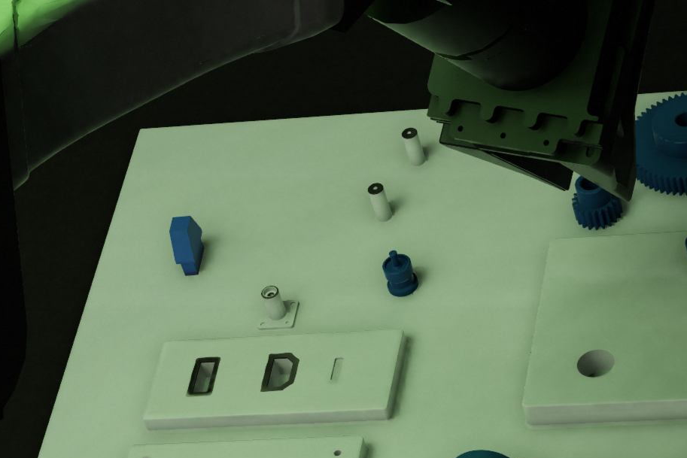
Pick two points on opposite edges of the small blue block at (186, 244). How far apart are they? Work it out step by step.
True size ≈ 2.9 cm
Edge pixels: (183, 216), (191, 275)
Size in pixels = √((191 - 183)² + (275 - 216)²) = 60 px
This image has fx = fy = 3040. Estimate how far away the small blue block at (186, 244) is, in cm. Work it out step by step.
Distance from the camera = focal length × true size / size in pixels = 3040 × 2.9 / 60 = 146.9 cm
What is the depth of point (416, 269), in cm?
143.4
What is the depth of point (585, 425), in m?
1.340
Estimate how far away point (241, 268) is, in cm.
146.2
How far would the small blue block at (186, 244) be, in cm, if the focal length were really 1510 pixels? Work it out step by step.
Distance from the camera = focal length × true size / size in pixels = 1510 × 2.9 / 60 = 73.0 cm
